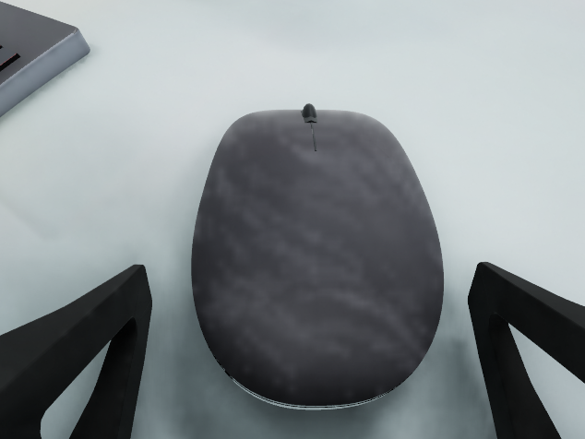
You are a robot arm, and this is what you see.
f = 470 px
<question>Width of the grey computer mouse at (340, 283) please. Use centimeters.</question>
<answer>6.2 cm</answer>
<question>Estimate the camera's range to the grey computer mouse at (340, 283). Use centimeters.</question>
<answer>9.9 cm</answer>
